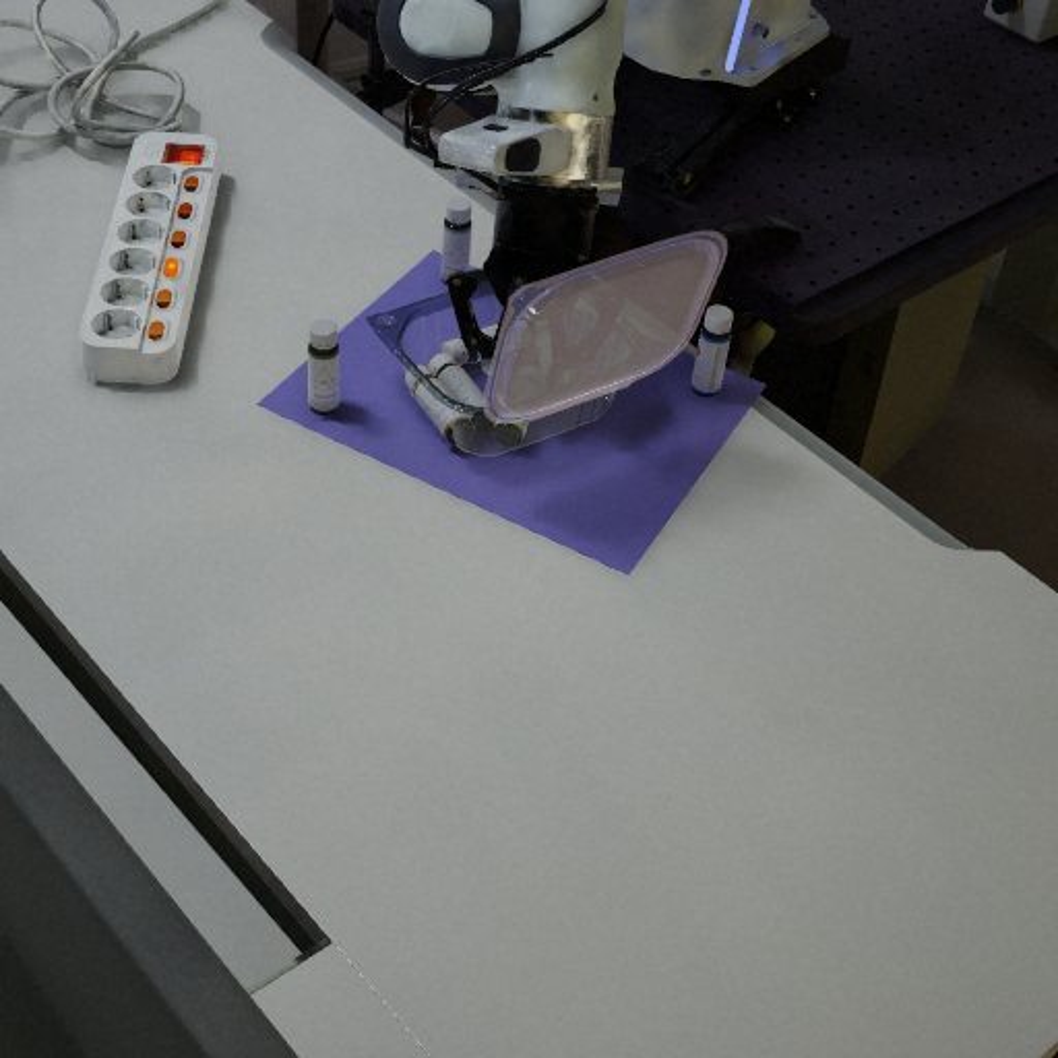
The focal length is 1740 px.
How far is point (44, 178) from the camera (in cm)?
157.3
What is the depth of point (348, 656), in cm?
118.7
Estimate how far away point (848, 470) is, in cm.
137.6
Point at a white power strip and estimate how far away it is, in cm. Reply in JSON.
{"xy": [172, 178], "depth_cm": 153.5}
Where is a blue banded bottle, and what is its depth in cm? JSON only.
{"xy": [707, 358], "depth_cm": 138.8}
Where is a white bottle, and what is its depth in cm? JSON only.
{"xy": [451, 232], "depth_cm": 145.8}
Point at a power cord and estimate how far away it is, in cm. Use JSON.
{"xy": [114, 141], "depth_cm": 158.2}
